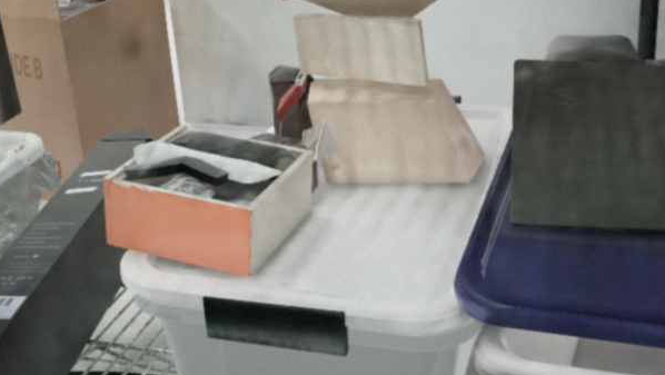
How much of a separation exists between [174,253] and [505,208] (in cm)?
27.1

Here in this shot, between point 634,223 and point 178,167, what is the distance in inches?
14.37

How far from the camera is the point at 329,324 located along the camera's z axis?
2.286 feet

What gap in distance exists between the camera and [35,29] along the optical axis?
1512 millimetres

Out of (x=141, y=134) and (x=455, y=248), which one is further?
(x=141, y=134)

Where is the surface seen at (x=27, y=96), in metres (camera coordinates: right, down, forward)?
(-0.504, -0.151, 1.574)

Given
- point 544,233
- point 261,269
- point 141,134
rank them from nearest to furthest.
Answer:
point 544,233, point 261,269, point 141,134

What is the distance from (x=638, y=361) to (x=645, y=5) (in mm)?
525

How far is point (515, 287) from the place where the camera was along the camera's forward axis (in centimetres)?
66.8

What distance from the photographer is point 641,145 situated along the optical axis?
799mm

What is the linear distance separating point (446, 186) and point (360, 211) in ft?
0.313

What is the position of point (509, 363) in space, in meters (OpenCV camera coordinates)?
(0.123, 0.122, 0.662)

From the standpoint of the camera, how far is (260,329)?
72.0 cm

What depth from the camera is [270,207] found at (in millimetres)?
775

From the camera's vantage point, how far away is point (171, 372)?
3.262ft

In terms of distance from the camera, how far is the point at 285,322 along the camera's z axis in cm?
71.0

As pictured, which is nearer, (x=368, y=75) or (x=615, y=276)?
(x=615, y=276)

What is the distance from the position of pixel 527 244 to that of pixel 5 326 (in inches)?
17.68

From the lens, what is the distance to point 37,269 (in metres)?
0.911

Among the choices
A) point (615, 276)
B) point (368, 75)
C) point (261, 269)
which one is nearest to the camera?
point (615, 276)

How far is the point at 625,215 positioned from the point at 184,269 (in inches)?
13.88

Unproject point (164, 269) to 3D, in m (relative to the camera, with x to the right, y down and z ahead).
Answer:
(-0.138, 0.068, 0.784)

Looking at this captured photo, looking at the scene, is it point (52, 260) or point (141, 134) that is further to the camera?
point (141, 134)
